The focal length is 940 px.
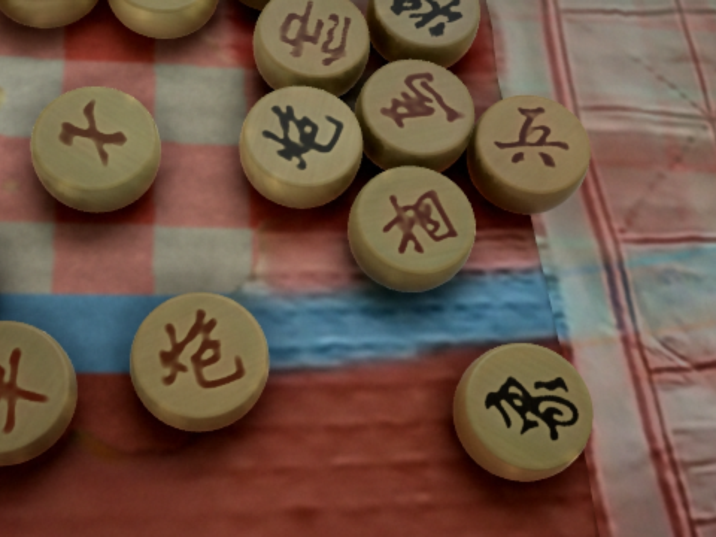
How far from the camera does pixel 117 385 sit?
0.593 feet

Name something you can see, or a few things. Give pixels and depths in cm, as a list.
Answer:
- red advisor chess disc (76,140): 18.9 cm
- red chariot (17,369): 16.9 cm

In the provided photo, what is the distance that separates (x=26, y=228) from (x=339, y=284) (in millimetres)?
66

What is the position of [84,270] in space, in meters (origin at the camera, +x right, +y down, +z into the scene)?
(-0.056, 0.000, 0.189)

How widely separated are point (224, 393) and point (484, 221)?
71 mm

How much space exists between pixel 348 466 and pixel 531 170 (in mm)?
74

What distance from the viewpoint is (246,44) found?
21.8 cm

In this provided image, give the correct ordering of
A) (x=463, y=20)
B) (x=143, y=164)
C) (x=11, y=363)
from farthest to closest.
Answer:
(x=463, y=20) > (x=143, y=164) > (x=11, y=363)

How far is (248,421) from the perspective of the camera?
182 millimetres

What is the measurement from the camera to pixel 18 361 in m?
0.169

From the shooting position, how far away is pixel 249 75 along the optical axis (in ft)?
0.705

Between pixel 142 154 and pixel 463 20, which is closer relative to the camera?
pixel 142 154

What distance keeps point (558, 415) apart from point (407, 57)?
0.088 m

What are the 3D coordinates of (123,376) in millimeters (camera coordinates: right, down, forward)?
(-46, 21, 182)

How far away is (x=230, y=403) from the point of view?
172 mm

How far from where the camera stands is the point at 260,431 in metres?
0.181

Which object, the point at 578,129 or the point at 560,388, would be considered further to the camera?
the point at 578,129

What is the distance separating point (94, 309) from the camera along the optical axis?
7.34 inches
